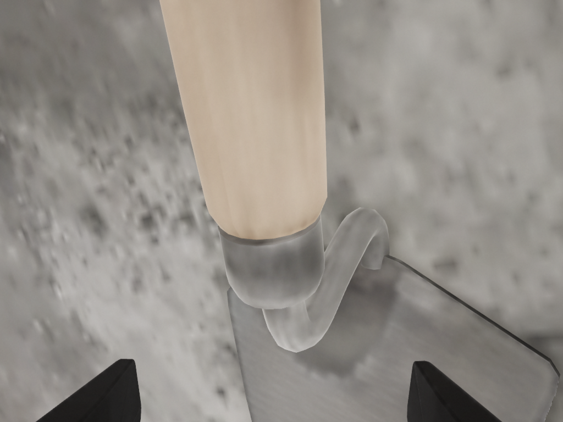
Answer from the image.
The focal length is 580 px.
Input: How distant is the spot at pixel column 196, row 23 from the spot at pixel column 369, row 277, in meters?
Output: 0.112 m.
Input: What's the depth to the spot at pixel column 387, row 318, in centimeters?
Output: 18.4 cm.
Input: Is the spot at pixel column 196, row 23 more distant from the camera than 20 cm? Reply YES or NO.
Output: NO.
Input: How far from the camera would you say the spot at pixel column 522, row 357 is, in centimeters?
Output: 16.5 cm.
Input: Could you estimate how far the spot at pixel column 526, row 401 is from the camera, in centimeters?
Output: 16.8 cm.
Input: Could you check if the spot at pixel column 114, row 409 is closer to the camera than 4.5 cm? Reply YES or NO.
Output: NO.
